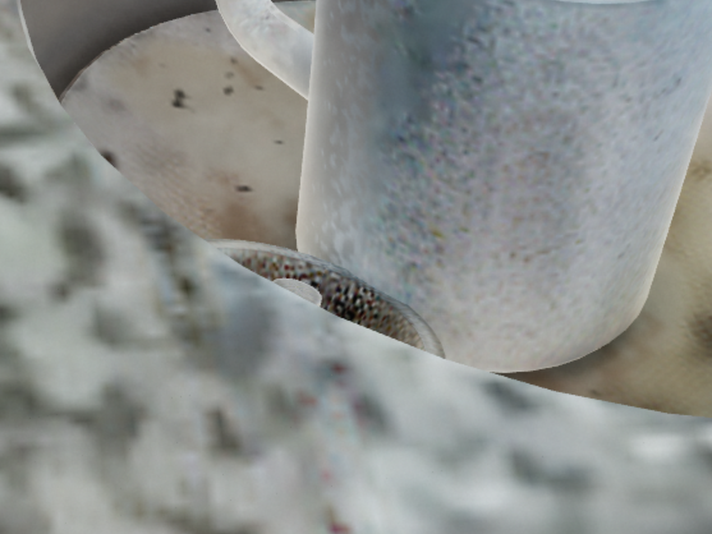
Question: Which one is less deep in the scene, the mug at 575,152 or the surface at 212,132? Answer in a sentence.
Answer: Looking at the mug at 575,152 and the surface at 212,132, the camera sits closer to the mug at 575,152.

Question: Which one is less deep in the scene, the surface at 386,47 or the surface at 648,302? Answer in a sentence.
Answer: Looking at the surface at 386,47 and the surface at 648,302, the camera sits closer to the surface at 386,47.

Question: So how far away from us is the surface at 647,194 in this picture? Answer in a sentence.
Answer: The camera is separated from the surface at 647,194 by 43.2 centimeters.

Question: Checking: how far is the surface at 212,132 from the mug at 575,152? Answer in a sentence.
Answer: In the real scene, the surface at 212,132 and the mug at 575,152 are separated by 11.6 centimeters, point to point.

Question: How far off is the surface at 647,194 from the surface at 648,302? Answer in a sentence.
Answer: The estimated distance from the surface at 647,194 to the surface at 648,302 is 5.0 centimeters.

